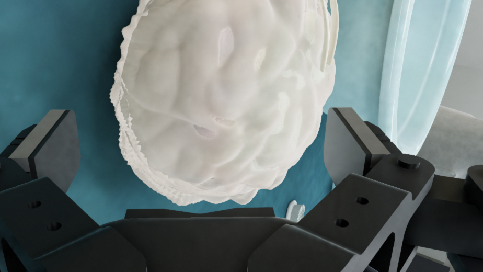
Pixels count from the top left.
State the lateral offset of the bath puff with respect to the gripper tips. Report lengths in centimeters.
2.0 to the right
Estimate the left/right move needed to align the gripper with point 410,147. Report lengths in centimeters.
16.9 to the right
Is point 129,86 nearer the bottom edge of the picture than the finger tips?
no
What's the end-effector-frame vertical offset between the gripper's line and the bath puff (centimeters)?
0.6 up
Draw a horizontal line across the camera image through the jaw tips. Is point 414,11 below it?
no
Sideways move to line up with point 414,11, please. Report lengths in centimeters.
20.7 to the right
